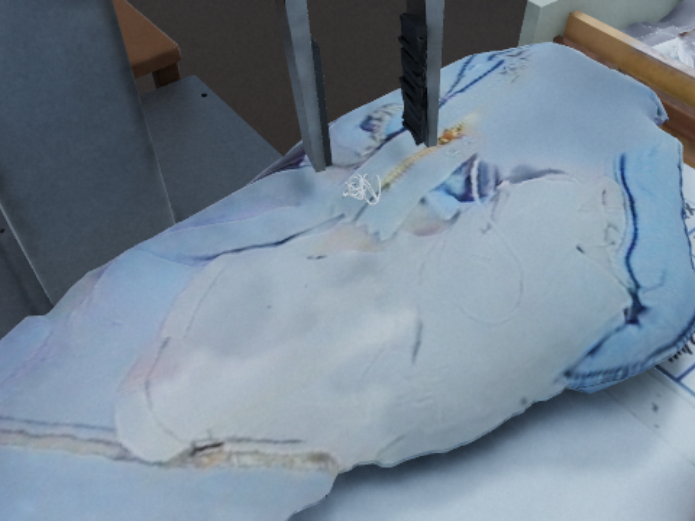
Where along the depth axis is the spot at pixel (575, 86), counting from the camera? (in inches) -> 14.4 inches
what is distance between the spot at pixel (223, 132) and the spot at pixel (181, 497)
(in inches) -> 30.6 inches
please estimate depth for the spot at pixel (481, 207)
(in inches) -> 11.9 inches
